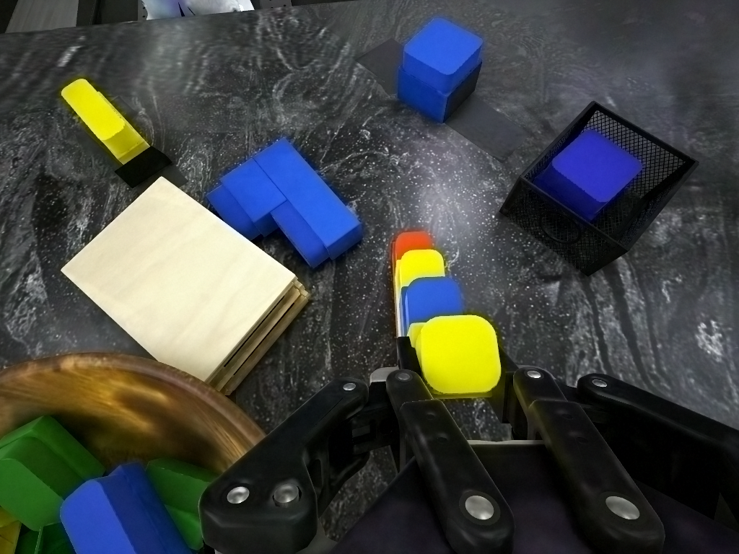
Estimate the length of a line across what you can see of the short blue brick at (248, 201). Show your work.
Real span ≈ 7.0 cm
Endpoints: (225, 174), (273, 231)
Span in the image = sqrt((273 - 225)^2 + (231 - 174)^2) = 75 px
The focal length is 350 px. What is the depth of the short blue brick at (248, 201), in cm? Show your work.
Distance from the camera = focal length * real span / span in the image = 350 * 7.0 / 75 = 32.7 cm
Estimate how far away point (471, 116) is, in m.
0.391
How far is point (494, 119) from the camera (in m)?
0.388
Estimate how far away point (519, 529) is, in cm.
6.6
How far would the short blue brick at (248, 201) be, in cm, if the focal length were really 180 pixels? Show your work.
Distance from the camera = focal length * real span / span in the image = 180 * 7.0 / 75 = 16.8 cm
